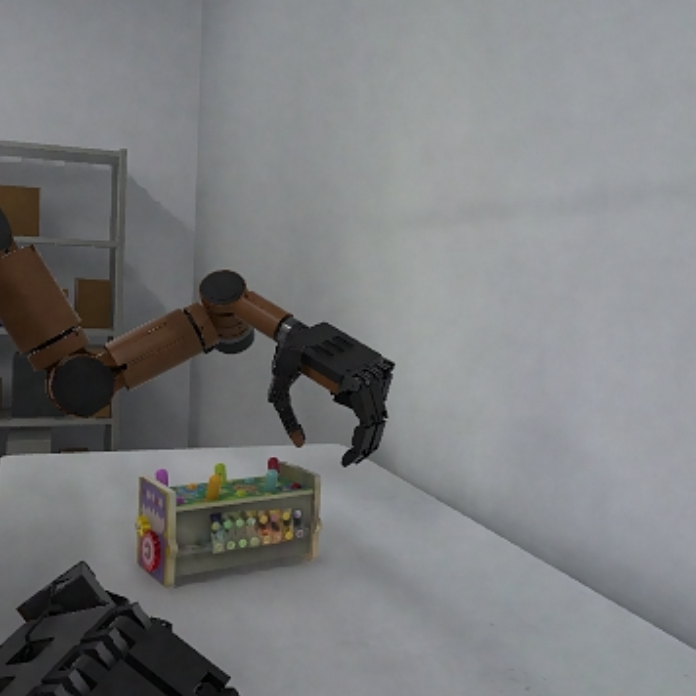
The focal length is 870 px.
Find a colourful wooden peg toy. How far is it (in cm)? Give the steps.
Position in the image: (200, 513)
Edge pixels: (136, 531), (318, 512)
Apparent span = sqrt((318 - 136)^2 + (531 - 512)^2) = 183 px
True span: about 26.8 cm
Distance = focal length * true span / apparent span = 870 * 26.8 / 183 = 127.4 cm
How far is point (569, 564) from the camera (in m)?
1.408
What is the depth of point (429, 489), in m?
1.901
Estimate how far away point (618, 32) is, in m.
1.319
